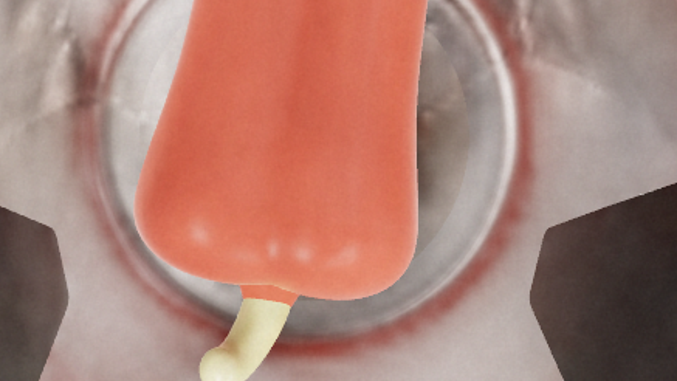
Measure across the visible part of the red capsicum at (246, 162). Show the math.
Real size ≈ 4.1 cm
Edges: (145, 158), (416, 170)
Apparent size = √((416 - 145)² + (170 - 158)²) = 271 px
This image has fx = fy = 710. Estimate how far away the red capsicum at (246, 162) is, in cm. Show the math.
Distance from the camera = focal length · real size / apparent size = 710 · 4.1 / 271 = 10.7 cm
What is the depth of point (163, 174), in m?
0.10
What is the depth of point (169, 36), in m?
0.14
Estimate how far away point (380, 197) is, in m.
0.10
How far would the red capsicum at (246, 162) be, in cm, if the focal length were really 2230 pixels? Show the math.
Distance from the camera = focal length · real size / apparent size = 2230 · 4.1 / 271 = 33.7 cm
